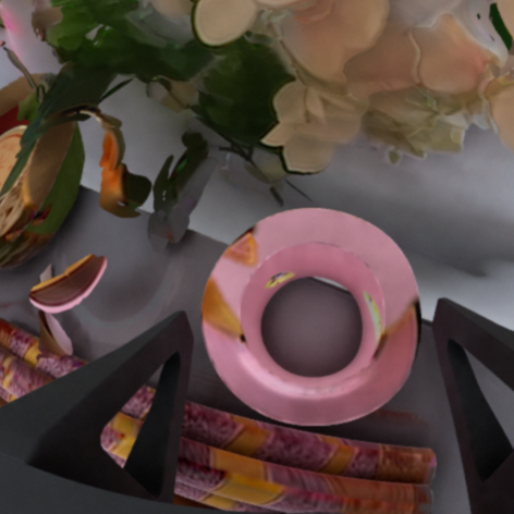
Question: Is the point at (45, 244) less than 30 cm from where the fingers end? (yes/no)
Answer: Yes

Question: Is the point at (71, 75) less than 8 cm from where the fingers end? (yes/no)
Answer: No

